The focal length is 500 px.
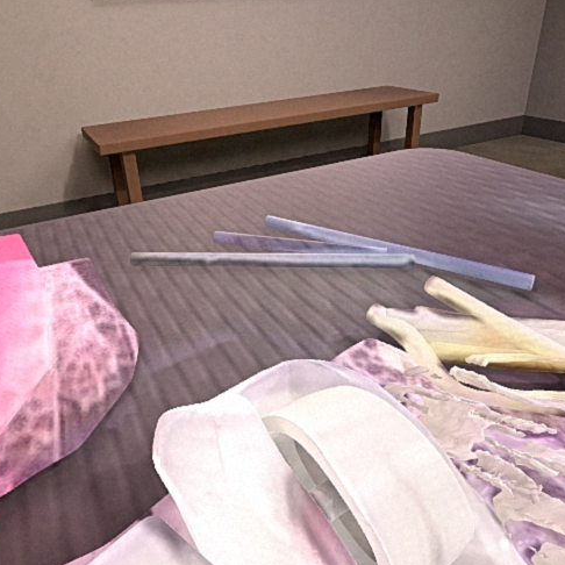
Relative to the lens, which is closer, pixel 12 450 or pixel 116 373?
pixel 12 450

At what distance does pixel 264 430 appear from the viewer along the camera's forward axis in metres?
0.10

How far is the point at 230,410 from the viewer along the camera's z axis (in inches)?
4.24

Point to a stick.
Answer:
(503,278)

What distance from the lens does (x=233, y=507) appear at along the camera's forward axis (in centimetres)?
10.1

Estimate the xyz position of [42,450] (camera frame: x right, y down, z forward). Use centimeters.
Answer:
(-7.5, 5.3, 15.4)

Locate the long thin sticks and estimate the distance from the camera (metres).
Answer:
[140, 260], 0.275 metres

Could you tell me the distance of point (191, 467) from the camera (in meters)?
0.11

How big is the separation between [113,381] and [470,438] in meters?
0.12

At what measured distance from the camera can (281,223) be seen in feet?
1.02

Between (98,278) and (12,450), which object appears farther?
(98,278)

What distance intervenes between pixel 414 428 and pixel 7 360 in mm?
122

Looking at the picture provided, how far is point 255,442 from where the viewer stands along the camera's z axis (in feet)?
0.33

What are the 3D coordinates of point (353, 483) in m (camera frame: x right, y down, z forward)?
(0.013, 0.036, 0.090)

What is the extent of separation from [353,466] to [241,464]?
22mm

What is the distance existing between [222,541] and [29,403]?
3.83 inches

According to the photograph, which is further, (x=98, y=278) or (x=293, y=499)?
(x=98, y=278)

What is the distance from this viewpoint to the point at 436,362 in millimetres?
183

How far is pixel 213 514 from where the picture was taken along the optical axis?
0.11 m
